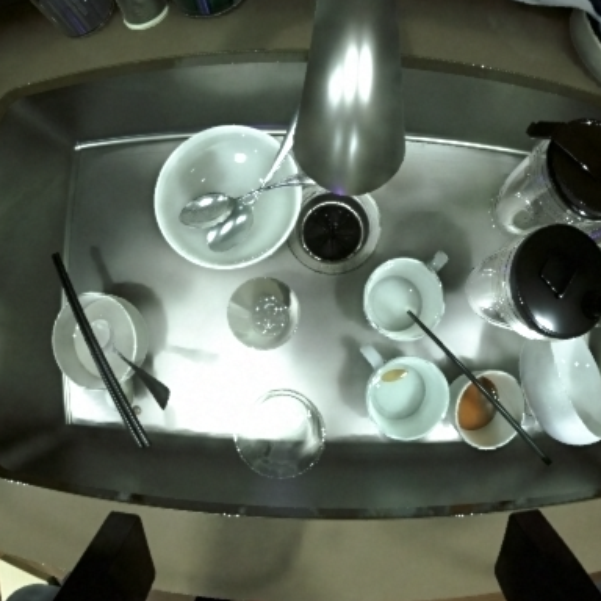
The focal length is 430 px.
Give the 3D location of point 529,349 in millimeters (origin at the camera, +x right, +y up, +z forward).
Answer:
(248, -51, 414)

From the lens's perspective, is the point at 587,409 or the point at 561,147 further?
the point at 587,409

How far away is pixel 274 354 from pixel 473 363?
247mm

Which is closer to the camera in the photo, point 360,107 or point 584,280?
point 360,107

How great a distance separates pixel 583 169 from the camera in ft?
0.995

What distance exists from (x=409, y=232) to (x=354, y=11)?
0.395 meters

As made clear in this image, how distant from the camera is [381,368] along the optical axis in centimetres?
43.3

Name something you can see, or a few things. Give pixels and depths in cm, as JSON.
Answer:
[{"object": "white mug", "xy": [399, 409], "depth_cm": 49.0}, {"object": "white bowl", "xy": [565, 381], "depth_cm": 47.8}]

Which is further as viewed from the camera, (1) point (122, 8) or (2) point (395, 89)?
(1) point (122, 8)

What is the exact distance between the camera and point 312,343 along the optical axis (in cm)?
50.8

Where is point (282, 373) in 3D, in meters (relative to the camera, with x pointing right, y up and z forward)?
(-0.022, -0.087, 0.506)

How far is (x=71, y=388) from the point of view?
510 millimetres

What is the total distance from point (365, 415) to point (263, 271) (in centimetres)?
21.4

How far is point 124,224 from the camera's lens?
51.6 centimetres

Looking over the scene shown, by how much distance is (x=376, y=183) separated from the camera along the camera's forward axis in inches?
6.76

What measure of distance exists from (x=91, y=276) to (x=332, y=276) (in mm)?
312

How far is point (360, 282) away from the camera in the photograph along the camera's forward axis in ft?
1.682

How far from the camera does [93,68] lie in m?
0.332
